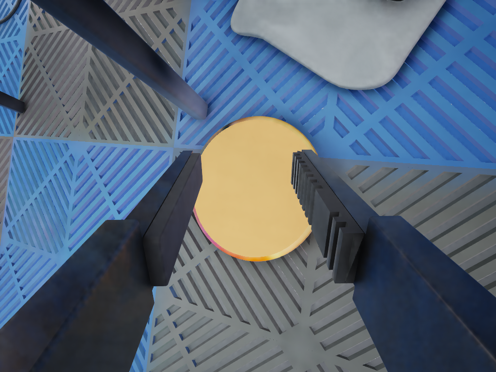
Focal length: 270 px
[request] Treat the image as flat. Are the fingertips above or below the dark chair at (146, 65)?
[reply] below
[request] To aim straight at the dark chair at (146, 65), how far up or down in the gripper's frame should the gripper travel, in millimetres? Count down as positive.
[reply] -37
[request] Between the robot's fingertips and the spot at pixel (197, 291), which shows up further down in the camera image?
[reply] the spot at pixel (197, 291)
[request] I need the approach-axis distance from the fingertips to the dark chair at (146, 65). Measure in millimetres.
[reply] 176
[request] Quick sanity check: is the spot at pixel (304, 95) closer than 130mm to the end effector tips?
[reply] no
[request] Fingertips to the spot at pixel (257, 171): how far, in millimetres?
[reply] 178
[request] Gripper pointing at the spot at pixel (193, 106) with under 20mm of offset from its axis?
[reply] no
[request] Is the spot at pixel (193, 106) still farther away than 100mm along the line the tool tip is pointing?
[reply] yes
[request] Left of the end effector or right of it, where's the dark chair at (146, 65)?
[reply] left
